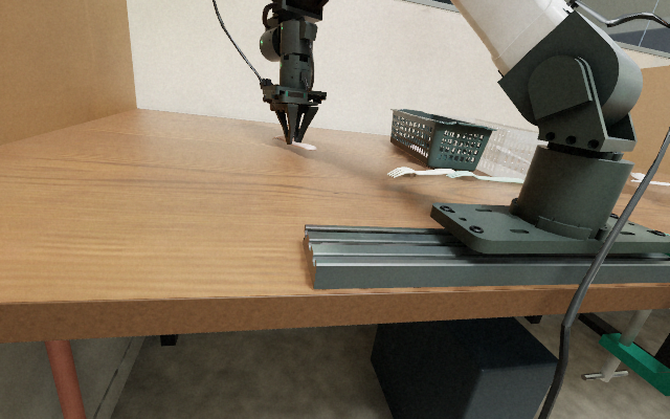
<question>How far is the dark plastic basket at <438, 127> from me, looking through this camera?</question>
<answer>From the lens, the dark plastic basket at <438, 127> is about 56.7 centimetres away.</answer>
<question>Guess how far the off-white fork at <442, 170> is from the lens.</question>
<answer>From the lens, the off-white fork at <442, 170> is about 57.0 centimetres away.</answer>
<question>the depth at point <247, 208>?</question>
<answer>From the viewpoint of this photo, point <247, 208> is 30.9 centimetres away.</answer>
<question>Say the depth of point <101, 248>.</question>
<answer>The distance from the camera to point <101, 248> comes out to 21.3 centimetres.</answer>
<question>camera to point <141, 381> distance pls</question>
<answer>Looking through the camera, point <141, 381> is about 91.3 centimetres away.</answer>
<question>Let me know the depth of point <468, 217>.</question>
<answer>The camera is separated from point <468, 217> by 24.7 centimetres.</answer>
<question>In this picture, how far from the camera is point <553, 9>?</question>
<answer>The range from the camera to point <553, 9> is 22.5 centimetres.</answer>
